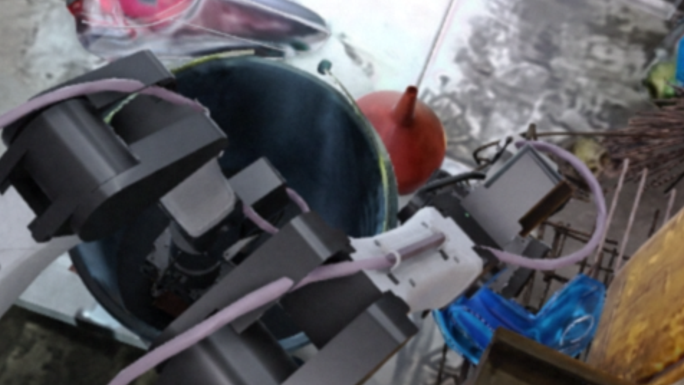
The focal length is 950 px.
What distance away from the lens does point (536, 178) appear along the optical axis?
0.752 meters

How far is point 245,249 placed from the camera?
1.091 metres

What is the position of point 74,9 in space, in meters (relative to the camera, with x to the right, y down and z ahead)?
(-0.361, -0.247, 1.300)

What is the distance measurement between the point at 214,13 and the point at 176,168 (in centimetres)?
68.9

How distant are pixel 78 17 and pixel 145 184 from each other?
28.43 inches

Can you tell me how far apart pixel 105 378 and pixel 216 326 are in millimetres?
710

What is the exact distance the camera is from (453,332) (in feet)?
3.231

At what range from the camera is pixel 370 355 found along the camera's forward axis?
50.5cm

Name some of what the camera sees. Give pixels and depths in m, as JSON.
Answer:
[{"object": "rusty metal wire rack", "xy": [624, 164], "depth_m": 1.130}]

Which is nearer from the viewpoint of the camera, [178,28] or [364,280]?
[364,280]

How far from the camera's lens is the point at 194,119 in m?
0.680

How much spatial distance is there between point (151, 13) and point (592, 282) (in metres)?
0.688

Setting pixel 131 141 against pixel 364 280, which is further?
pixel 131 141

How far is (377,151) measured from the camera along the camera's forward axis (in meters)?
1.017

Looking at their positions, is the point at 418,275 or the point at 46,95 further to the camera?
the point at 46,95

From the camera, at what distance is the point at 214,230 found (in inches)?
34.87

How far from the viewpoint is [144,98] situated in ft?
2.346

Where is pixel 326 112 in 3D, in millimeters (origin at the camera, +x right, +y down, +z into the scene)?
(-17, -89, 1069)
